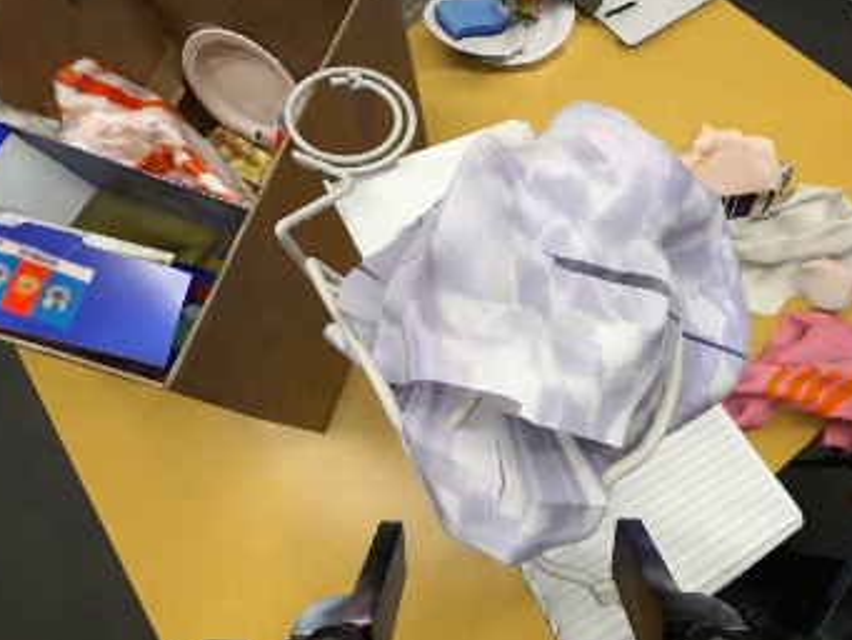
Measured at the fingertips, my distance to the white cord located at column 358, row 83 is 34.9 centimetres.
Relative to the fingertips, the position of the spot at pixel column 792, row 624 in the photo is lower.
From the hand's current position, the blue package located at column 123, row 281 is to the left.
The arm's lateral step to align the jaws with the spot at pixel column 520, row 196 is 0.6 centimetres right.
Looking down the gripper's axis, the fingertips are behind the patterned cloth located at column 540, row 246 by 3.9 centimetres.
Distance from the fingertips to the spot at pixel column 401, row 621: 43.0 centimetres.
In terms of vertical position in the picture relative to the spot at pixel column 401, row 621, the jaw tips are further up.
